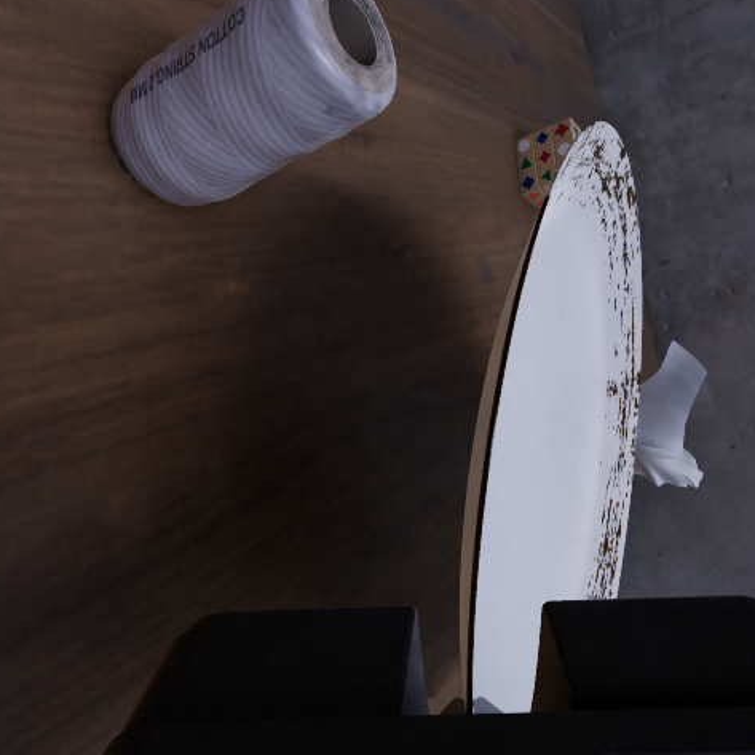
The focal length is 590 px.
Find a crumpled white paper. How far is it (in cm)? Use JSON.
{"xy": [679, 387], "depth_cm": 43.7}
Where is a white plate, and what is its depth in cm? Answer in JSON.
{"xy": [564, 356], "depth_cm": 23.0}
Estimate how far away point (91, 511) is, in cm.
19.0
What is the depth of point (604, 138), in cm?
20.2
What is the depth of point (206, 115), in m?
0.190
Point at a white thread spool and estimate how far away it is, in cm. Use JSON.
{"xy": [216, 110], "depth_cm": 18.8}
